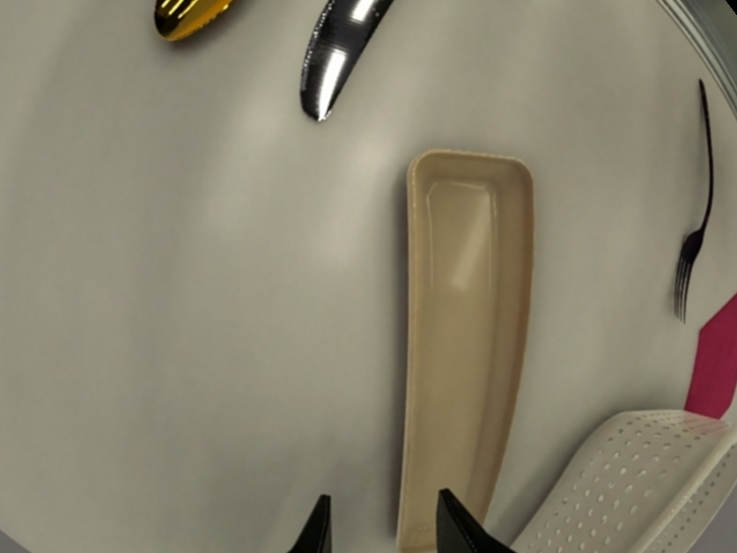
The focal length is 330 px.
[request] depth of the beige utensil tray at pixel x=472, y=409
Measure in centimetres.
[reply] 14.1
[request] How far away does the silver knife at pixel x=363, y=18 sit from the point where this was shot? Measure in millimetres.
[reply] 107
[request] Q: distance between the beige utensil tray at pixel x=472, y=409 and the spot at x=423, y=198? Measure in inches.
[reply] 3.9
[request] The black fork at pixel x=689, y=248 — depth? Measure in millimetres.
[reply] 155
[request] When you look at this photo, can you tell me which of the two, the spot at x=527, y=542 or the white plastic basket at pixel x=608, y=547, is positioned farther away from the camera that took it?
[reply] spot at x=527, y=542
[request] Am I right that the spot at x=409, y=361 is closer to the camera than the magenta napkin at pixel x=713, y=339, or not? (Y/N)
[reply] Y
